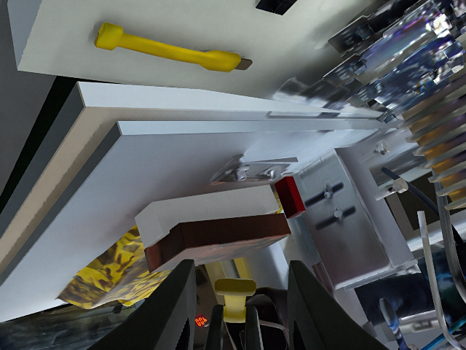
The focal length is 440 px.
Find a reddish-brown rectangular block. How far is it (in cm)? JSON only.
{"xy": [190, 244], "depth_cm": 24.9}
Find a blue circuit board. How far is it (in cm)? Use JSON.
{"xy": [435, 69], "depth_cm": 21.0}
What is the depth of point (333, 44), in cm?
18.6
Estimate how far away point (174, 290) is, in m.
0.09
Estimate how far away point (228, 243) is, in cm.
26.9
